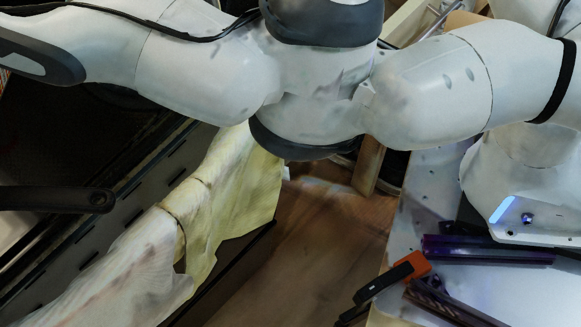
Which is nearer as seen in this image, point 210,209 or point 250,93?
point 250,93

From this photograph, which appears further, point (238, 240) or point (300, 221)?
point (300, 221)

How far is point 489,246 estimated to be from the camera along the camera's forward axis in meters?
1.713

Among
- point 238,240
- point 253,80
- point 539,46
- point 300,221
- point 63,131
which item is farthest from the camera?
point 300,221

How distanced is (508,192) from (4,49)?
0.686 meters

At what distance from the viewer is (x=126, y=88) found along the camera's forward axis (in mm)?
1661

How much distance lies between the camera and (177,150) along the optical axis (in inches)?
67.21

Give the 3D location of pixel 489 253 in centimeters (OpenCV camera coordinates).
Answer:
(26.0, 11.7, 170.0)

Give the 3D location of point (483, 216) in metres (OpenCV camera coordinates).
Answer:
(0.253, 0.069, 1.702)

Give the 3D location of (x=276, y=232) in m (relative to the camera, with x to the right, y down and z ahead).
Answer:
(-0.029, 0.138, 2.601)

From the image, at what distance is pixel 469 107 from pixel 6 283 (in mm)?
611

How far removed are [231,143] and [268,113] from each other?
1.396 feet

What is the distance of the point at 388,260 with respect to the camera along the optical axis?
1.714 meters

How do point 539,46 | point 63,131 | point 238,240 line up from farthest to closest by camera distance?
point 238,240
point 63,131
point 539,46

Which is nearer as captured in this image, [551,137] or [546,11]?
[546,11]

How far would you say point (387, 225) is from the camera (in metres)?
2.628

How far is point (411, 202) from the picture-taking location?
5.757 feet

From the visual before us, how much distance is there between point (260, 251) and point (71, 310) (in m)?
0.859

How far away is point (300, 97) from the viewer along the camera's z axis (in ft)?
4.153

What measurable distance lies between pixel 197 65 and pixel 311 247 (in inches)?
55.53

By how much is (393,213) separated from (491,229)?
950 mm

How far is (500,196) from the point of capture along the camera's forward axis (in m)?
1.646

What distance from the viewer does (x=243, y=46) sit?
1222 mm
